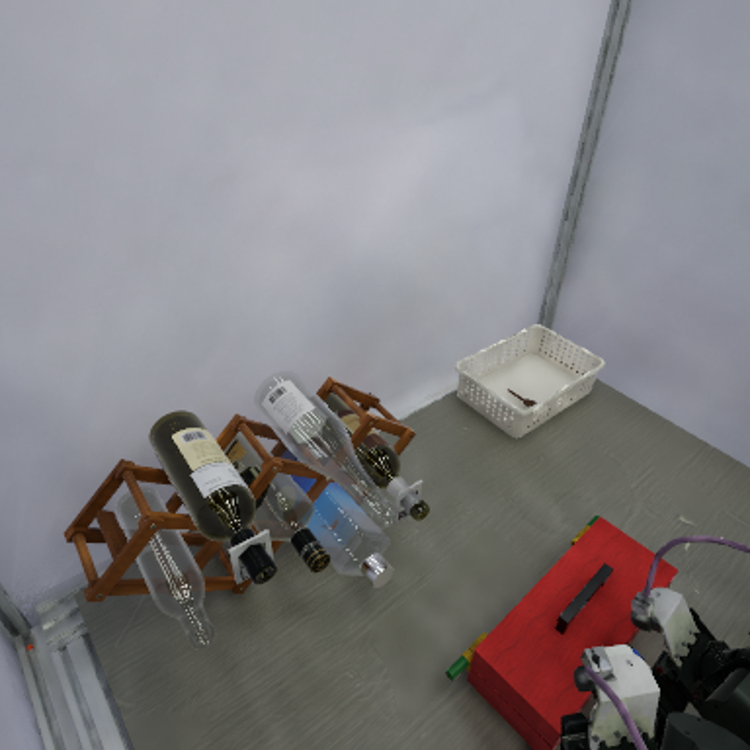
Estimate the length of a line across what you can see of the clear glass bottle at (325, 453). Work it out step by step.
Physical span: about 7.2 cm
Edge pixels: (309, 468), (349, 433)
Span in pixels = sqrt((349 - 309)^2 + (468 - 433)^2) = 53 px
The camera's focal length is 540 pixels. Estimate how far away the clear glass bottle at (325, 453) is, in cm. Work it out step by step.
Distance from the camera = focal length * physical span / span in pixels = 540 * 7.2 / 53 = 73.4 cm
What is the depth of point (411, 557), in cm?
88.7
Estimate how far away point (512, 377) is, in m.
1.294
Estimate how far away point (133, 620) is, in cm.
77.7
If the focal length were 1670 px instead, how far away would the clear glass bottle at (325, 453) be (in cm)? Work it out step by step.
Distance from the camera = focal length * physical span / span in pixels = 1670 * 7.2 / 53 = 226.9 cm
